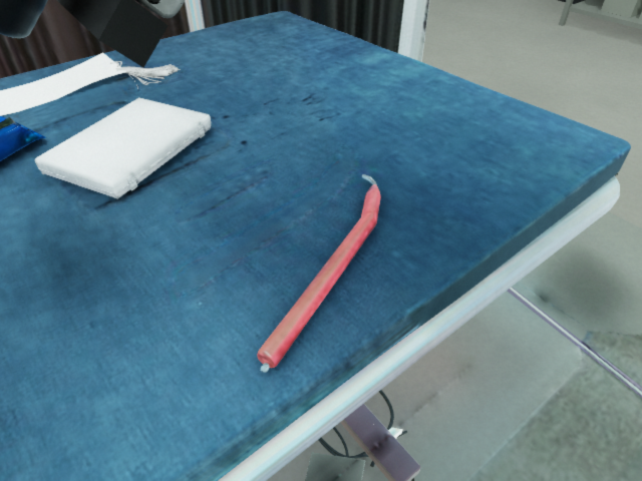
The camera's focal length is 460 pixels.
- Which is farther out, the flat white case at pixel (105, 149) or the white bookmark at pixel (11, 97)?
- the white bookmark
- Tell me the distance between the camera and the long red stick at pixel (370, 206). [centimetres]
- approx. 36.7 centimetres
- Please determine how far apart the flat white case at pixel (105, 149) and the long red stick at pixel (370, 206) are. [centimetres]
- approx. 25.0 centimetres
- For the log: distance between point (153, 95) and the white bookmark at pixel (11, 97)? [centimetres]
- approx. 16.8 centimetres
- Estimate the camera's range to point (110, 291). [centimetres]
- approx. 31.9 centimetres
- Depth of point (153, 95) minus depth of point (450, 254)? [centimetres]
- approx. 20.2 centimetres
- What's the spatial distance between point (286, 92) and point (450, 254)? [centimetres]
- approx. 31.1 centimetres
- Of point (286, 92) and point (11, 429), which lies nearer to the camera?
- point (11, 429)
